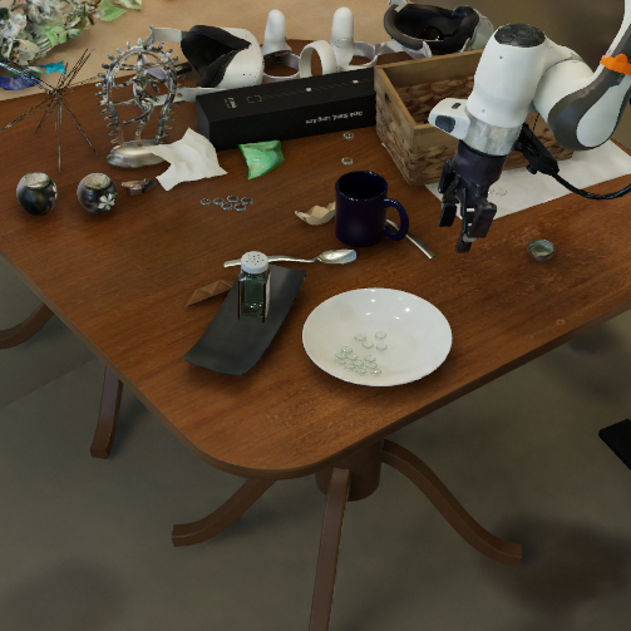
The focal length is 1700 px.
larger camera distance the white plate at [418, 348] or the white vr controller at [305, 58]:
white vr controller
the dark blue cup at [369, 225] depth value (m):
2.66
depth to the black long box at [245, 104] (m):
2.89
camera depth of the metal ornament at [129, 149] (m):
2.85
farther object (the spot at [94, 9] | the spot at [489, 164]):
spot at [94, 9]
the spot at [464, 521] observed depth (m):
3.16
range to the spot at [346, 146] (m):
2.91
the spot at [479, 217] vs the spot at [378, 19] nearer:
spot at [479, 217]
